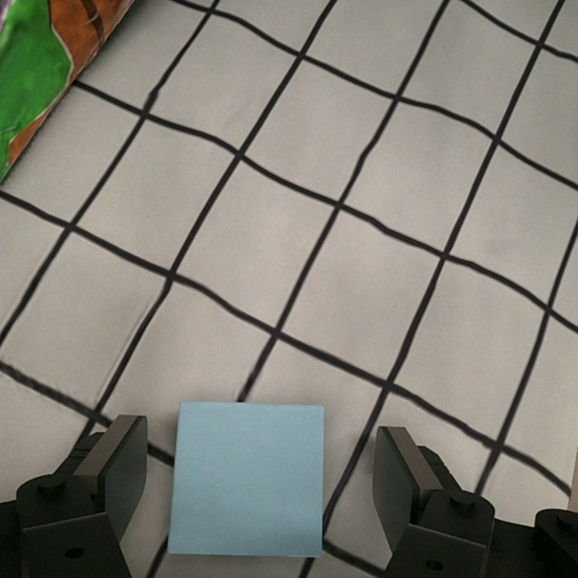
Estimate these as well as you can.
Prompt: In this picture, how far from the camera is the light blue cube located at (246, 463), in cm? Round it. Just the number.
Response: 13

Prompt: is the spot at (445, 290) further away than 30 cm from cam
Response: No.

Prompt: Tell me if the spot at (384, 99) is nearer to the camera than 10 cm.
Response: No.

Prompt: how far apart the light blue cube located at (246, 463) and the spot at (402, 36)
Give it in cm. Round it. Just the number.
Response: 16

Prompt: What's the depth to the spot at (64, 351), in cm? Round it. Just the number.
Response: 17

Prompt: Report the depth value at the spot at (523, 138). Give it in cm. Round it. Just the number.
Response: 20

